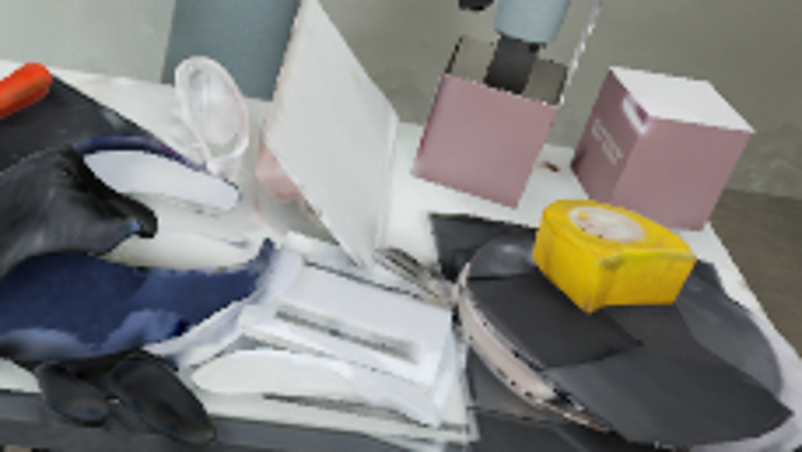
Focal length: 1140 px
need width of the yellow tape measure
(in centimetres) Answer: 10.1 cm
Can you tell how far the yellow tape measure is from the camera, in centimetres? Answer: 75.4 cm
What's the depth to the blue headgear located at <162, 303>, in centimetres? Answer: 65.6 cm
